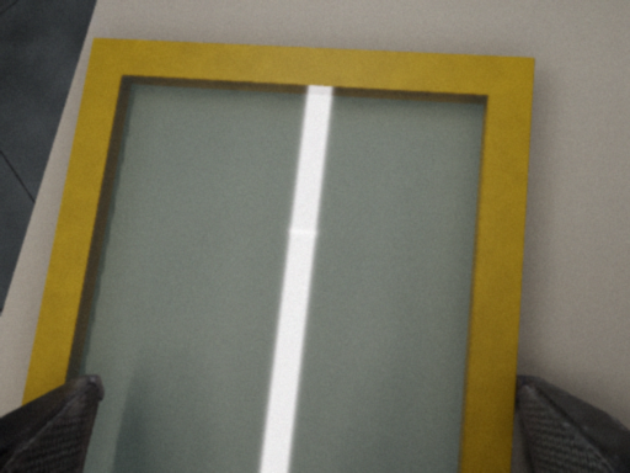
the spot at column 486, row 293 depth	104 mm.
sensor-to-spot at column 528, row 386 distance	98 mm.
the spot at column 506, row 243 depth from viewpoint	105 mm.
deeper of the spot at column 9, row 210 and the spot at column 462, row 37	The spot at column 9, row 210.
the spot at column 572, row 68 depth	115 mm.
